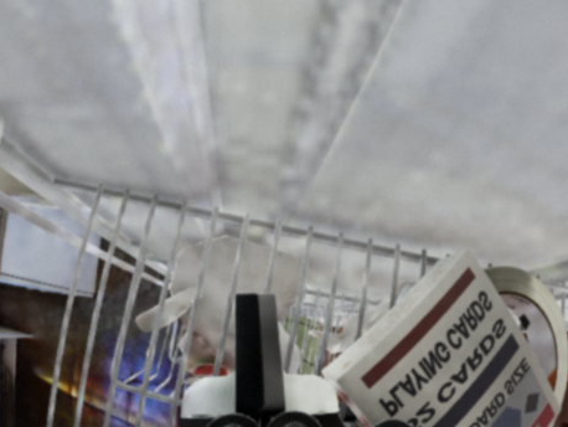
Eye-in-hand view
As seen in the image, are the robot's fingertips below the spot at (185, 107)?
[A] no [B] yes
[B]

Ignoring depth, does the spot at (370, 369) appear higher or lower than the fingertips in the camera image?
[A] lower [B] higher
[A]

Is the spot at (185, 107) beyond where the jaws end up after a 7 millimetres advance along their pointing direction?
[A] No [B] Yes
[B]

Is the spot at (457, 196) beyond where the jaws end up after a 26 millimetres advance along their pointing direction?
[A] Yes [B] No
[B]

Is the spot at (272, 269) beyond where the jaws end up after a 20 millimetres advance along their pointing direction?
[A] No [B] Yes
[B]

